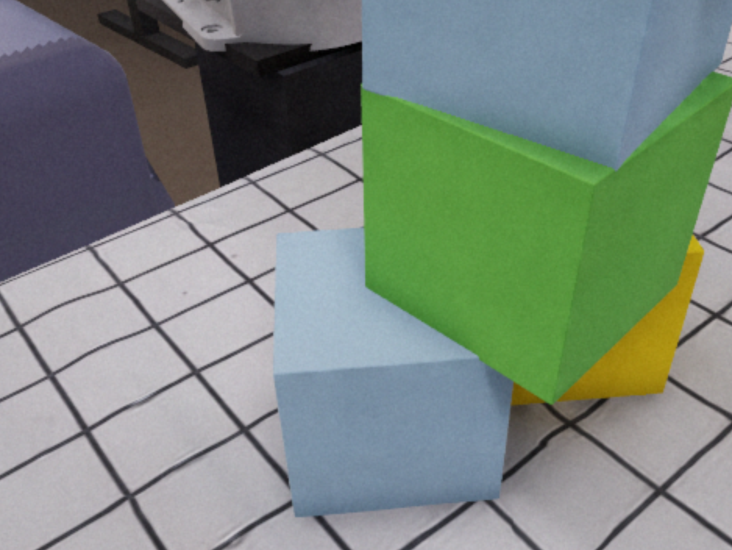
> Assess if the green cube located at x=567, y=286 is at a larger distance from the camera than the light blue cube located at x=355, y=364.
no
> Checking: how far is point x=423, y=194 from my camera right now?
7.9 inches
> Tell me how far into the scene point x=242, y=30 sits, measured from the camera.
22.4 inches
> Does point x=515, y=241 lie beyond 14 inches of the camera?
no
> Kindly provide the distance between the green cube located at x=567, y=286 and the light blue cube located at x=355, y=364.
2.6 inches
